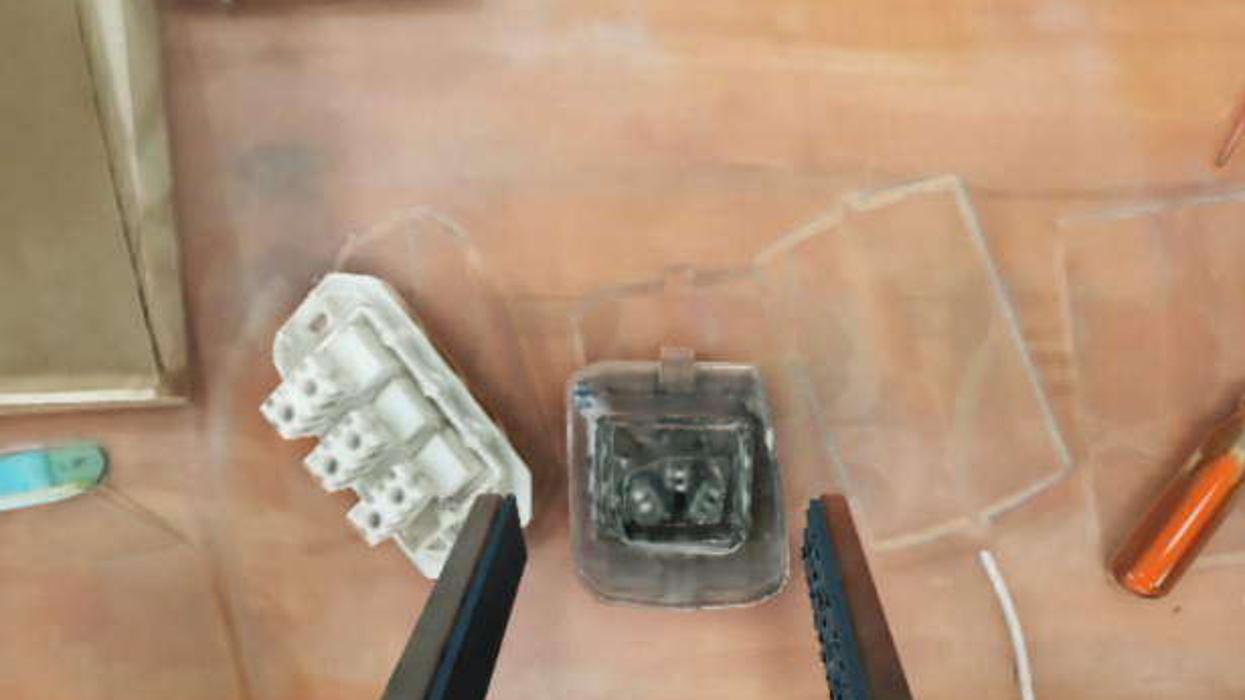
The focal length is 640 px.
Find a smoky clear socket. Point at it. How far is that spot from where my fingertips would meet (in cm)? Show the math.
Where the fingertips would meet: at (661, 527), depth ≈ 15.0 cm
Smoky clear socket: at (719, 504), depth ≈ 19.0 cm
Ahead = object depth − fingertip depth = 19.0 − 15.0 = 4.0 cm
Right of the fingertips ≈ 1.5 cm
Down from the fingertips ≈ 0.2 cm
Distance = √(ahead² + right² + down²) = √(4.0² + 1.5² + 0.2²) = 4.3 cm
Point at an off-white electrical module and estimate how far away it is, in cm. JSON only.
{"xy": [357, 353], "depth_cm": 19.2}
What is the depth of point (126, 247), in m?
0.196
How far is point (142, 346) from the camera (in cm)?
19.4
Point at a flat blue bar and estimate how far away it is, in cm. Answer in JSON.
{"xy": [1, 492], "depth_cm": 21.5}
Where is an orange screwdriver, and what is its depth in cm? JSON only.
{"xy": [1148, 559], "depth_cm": 20.6}
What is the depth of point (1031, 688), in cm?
22.0
